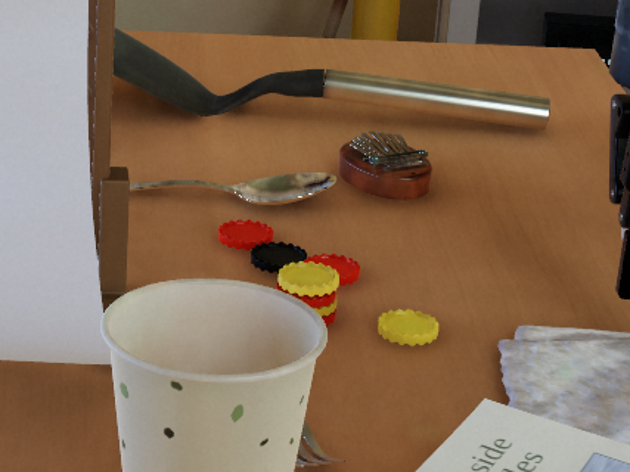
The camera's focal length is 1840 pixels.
I'm wondering how far the paper cup near (176, 409) is from the black spatula near (465, 103). Tell me briefly.
Approximately 61.7 centimeters.
I'm wondering how far the yellow disc near (390, 323) is from the silver spoon near (254, 193). Tell me briefly.
Approximately 18.9 centimeters.
I'm wondering how far the point at (136, 132) is from the point at (385, 381). Tell me briefly.
Approximately 36.7 centimeters.
I'm wondering how far the point at (505, 173) is from the black disc near (275, 261). Tell me briefly.
Approximately 22.7 centimeters.
I'm wondering how far the point at (433, 326) is from the point at (582, 42). Tell me briefly.
Approximately 187.7 centimeters.
